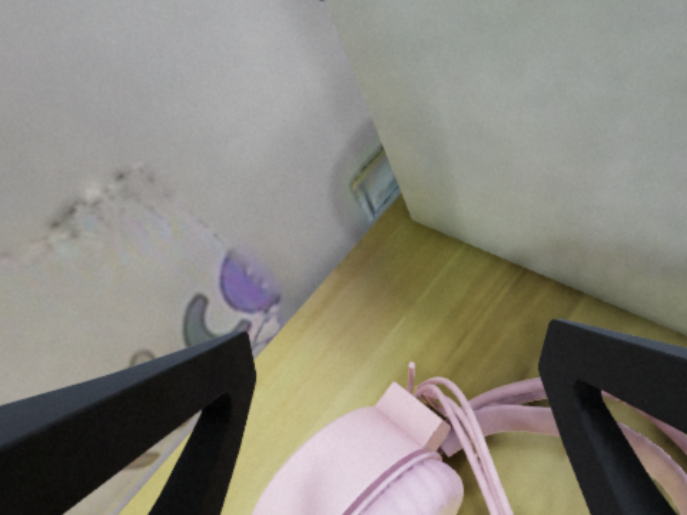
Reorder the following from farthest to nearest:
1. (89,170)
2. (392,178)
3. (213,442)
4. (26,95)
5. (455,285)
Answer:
(392,178), (455,285), (89,170), (26,95), (213,442)

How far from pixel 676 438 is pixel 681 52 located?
162 millimetres

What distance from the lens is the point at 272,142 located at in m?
0.248

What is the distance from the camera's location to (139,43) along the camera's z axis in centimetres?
18.4

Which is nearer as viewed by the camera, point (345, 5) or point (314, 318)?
point (345, 5)

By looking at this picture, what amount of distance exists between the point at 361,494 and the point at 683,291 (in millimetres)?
174

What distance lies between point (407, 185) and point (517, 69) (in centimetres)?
12.8

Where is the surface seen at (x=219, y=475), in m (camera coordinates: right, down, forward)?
(-0.023, 0.042, 0.066)

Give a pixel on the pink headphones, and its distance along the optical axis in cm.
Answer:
(355, 509), 11.5 cm

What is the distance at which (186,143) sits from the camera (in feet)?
0.687

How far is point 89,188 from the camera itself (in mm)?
181

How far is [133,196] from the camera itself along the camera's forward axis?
0.197 meters

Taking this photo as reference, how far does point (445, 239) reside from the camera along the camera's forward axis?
0.913 feet

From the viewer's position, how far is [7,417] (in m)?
0.037

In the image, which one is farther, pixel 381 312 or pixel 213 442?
pixel 381 312

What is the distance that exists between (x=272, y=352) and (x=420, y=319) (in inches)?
4.76

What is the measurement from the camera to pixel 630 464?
0.054 meters

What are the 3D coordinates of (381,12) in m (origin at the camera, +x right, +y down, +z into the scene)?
(0.019, -0.103, 0.171)
